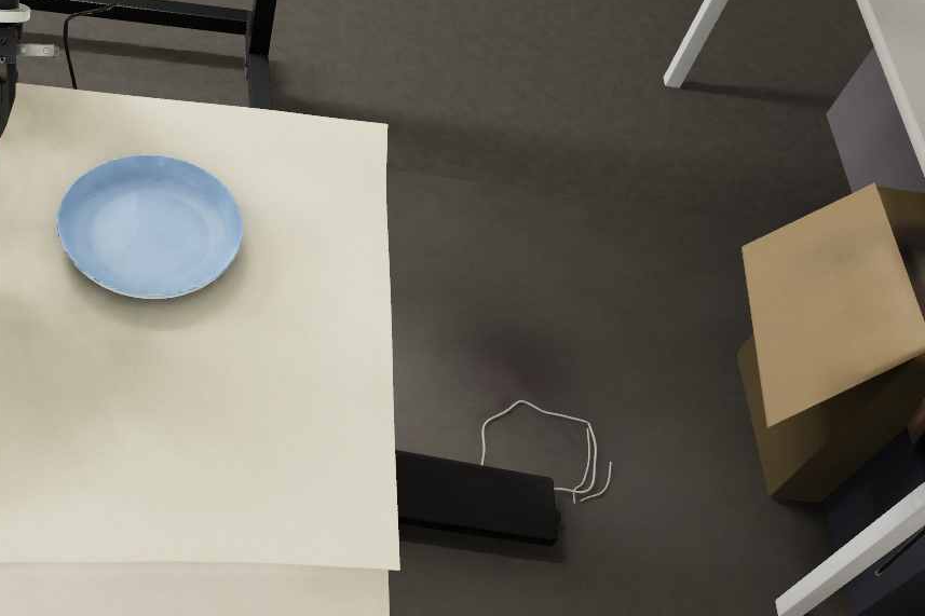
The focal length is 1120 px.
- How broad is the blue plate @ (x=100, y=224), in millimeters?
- Somewhere near 191 mm.
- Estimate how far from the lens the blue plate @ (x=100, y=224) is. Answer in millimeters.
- About 1186 mm from the camera.
